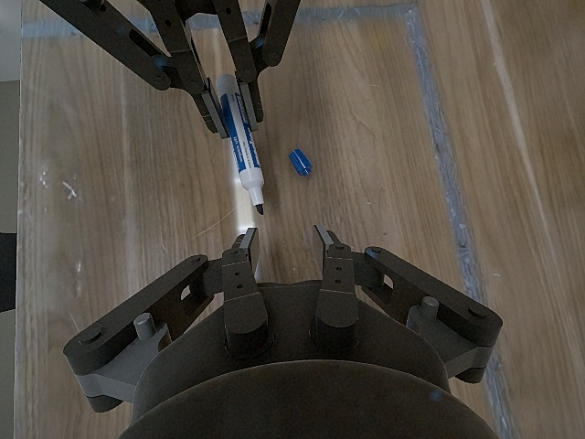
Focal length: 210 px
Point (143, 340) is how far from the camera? 70 mm or so.
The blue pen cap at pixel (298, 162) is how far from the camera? 215 mm or so.
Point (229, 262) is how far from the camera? 103 mm or so.
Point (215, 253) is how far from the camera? 218 mm or so.
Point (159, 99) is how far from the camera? 235 mm or so.
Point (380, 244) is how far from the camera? 225 mm or so.
